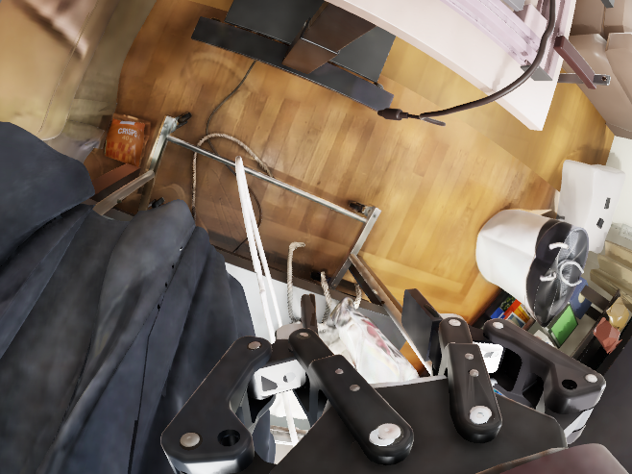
Measure the straight-line distance from the metal clothes rack at pixel x=370, y=219 to the crisps at pixel x=131, y=134. [inches] Format: JSON
=> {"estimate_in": 32.3}
Quick one: the laundry basket at pixel x=554, y=265 or the spot at x=117, y=67, which is farther out from the camera? Format: JSON
=> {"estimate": "laundry basket at pixel x=554, y=265"}
In the actual world, the laundry basket at pixel x=554, y=265 is how far from the white hanger at pixel x=249, y=226? [inches] Format: JSON
=> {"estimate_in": 45.7}
